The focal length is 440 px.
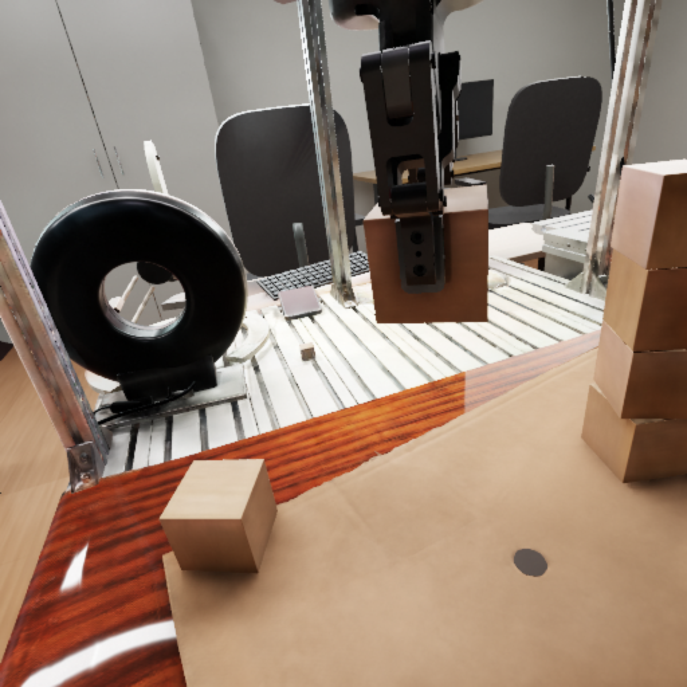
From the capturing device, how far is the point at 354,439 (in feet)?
1.51

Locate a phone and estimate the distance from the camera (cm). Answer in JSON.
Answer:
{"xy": [302, 305], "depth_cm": 81.5}

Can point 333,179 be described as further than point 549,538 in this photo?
Yes

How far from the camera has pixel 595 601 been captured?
0.905ft

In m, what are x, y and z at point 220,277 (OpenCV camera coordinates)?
(-0.149, -0.081, 0.528)

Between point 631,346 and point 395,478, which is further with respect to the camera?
point 395,478

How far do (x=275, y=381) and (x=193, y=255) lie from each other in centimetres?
19.4

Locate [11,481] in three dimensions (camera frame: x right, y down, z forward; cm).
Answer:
(-124.8, 51.7, 163.5)

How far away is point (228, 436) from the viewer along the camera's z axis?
1.616 ft

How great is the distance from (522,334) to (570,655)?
44.1 cm

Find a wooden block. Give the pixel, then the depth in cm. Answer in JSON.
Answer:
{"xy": [646, 396], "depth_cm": 32.5}

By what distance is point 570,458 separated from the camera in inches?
15.30

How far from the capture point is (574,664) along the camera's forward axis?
24.6cm

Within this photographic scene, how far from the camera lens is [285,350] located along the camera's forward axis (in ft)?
2.21

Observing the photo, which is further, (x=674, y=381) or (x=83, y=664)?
(x=674, y=381)

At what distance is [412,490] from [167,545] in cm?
21.3

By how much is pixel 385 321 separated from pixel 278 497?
0.23 meters

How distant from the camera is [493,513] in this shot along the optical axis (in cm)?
34.5

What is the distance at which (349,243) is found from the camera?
5.513 ft
